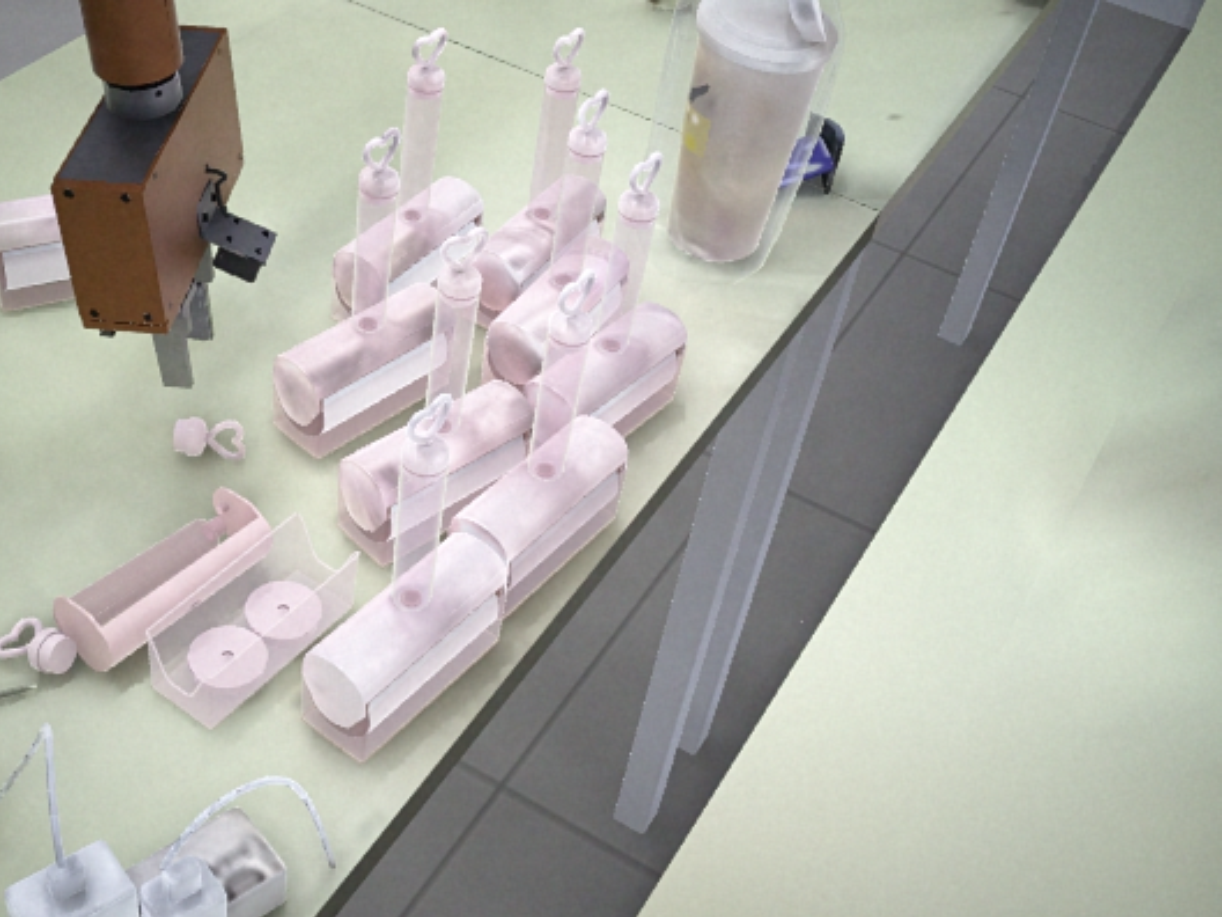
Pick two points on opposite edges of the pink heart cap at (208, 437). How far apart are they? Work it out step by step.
Real size ≈ 3.9 cm
Edges: (173, 435), (242, 439)
Size in the image = √((242 - 173)² + (439 - 435)²) = 69 px
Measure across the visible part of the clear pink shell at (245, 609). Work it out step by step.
Real size ≈ 6.0 cm
Edges: (215, 574), (291, 662)
Size in the image = √((291 - 215)² + (662 - 574)²) = 116 px
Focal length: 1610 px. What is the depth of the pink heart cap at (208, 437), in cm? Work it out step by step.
Depth = focal length · real size / size in the image = 1610 · 3.9 / 69 = 91.0 cm
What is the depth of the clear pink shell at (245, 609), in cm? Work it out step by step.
Depth = focal length · real size / size in the image = 1610 · 6.0 / 116 = 83.3 cm
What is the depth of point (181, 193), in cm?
78.7
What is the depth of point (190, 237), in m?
0.808
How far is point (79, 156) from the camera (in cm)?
75.1
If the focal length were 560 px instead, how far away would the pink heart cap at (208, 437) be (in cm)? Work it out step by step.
Depth = focal length · real size / size in the image = 560 · 3.9 / 69 = 31.7 cm
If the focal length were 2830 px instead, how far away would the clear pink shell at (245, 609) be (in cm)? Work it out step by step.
Depth = focal length · real size / size in the image = 2830 · 6.0 / 116 = 146.4 cm
